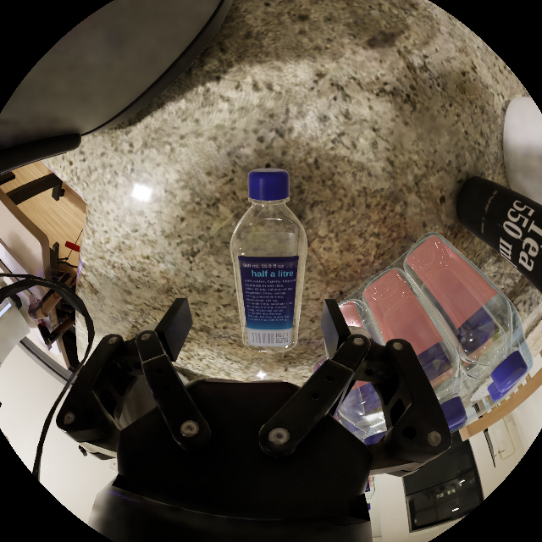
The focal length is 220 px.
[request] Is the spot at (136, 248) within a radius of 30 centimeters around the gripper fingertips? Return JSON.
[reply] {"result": true}
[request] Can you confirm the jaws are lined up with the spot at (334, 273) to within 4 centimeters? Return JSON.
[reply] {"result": false}
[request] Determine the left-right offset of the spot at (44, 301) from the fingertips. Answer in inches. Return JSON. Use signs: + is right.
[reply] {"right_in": -17.0}
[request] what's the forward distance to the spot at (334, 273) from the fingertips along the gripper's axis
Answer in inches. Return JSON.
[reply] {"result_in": 3.4}
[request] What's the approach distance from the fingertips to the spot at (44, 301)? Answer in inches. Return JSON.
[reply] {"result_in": 3.1}
